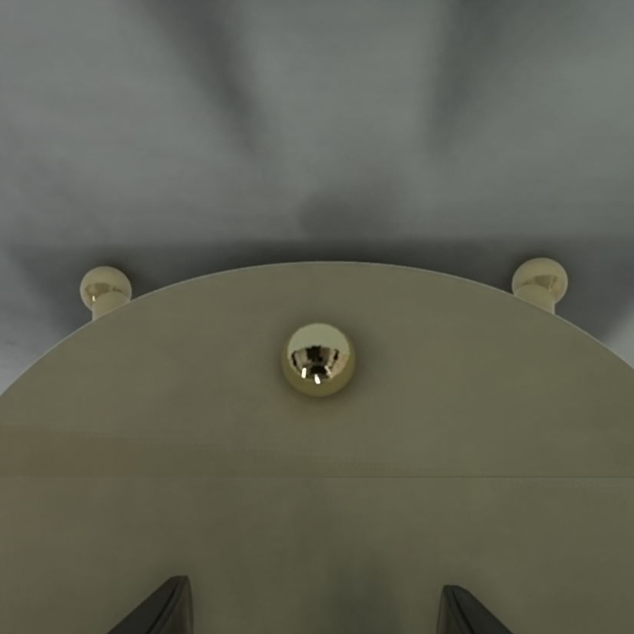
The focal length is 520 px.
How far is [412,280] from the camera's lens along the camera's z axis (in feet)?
0.551

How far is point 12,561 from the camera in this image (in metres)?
0.122

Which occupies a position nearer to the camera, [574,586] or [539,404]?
[574,586]

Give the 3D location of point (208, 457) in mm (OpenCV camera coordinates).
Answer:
(-29, 38, 137)

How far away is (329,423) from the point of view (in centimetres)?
14.2

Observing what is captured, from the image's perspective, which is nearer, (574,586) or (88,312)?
(574,586)

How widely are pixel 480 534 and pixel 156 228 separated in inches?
5.24

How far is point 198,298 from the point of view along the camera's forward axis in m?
0.165

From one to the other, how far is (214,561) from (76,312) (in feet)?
0.439

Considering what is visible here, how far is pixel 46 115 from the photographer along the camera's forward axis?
13.8cm

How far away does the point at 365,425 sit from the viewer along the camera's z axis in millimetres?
141

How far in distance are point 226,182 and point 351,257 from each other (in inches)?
2.07

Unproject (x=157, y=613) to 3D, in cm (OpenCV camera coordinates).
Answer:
(-2.4, 4.4, 7.3)

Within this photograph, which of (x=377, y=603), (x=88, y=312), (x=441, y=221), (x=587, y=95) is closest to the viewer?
(x=377, y=603)

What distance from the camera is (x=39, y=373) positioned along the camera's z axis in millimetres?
151

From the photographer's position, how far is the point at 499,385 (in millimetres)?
148

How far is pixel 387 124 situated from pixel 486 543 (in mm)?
109

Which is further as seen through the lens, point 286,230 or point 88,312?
point 88,312

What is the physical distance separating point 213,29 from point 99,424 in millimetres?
103

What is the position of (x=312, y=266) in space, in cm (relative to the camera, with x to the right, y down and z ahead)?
(-0.2, -1.6, 17.2)

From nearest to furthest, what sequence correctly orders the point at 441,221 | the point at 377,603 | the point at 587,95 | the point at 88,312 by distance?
the point at 377,603 < the point at 587,95 < the point at 441,221 < the point at 88,312

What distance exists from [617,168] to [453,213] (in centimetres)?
4.5

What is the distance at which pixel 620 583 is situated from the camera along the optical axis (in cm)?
11.9
